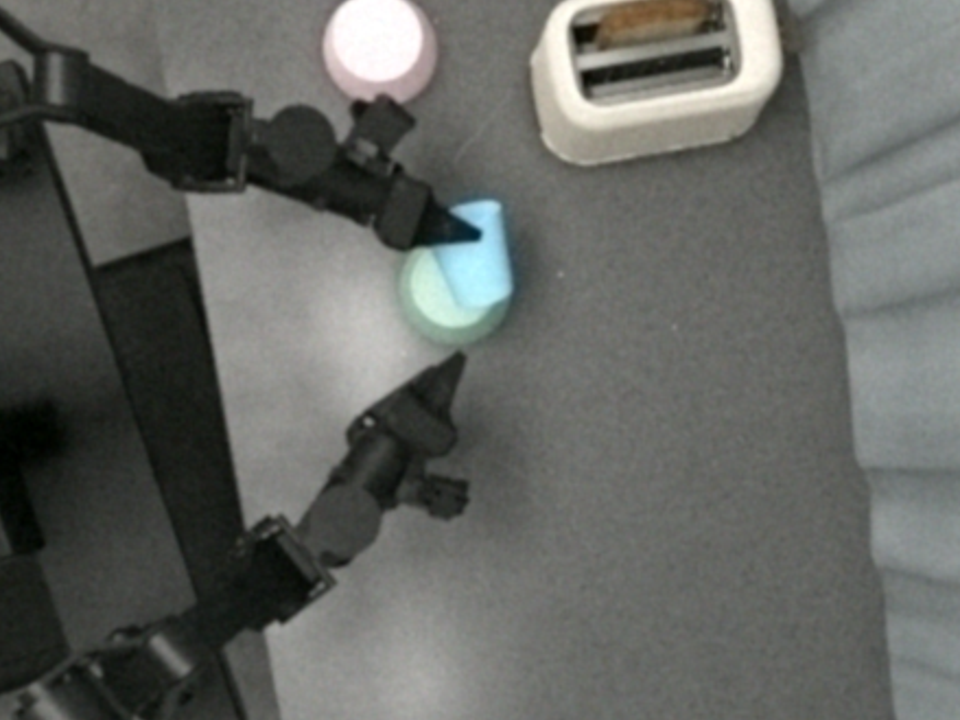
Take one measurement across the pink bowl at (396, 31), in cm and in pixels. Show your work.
Physical size ≈ 11.3 cm
Opposite edges: (323, 41), (437, 50)
Apparent size = √((437 − 323)² + (50 − 41)²) = 114 px
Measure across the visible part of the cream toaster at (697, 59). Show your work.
Physical size ≈ 27.3 cm
Opposite edges: (529, 88), (802, 42)
Apparent size = √((802 − 529)² + (88 − 42)²) = 277 px
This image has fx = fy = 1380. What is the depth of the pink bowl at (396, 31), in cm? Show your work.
Depth = focal length × physical size / apparent size = 1380 × 11.3 / 114 = 136.8 cm
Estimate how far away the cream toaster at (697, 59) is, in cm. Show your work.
Depth = focal length × physical size / apparent size = 1380 × 27.3 / 277 = 136.0 cm
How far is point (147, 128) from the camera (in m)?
1.060
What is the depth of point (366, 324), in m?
1.429
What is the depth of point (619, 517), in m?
1.460
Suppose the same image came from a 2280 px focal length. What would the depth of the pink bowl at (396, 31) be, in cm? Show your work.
Depth = focal length × physical size / apparent size = 2280 × 11.3 / 114 = 226.0 cm
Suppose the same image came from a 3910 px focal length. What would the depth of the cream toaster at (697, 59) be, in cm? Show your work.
Depth = focal length × physical size / apparent size = 3910 × 27.3 / 277 = 385.4 cm
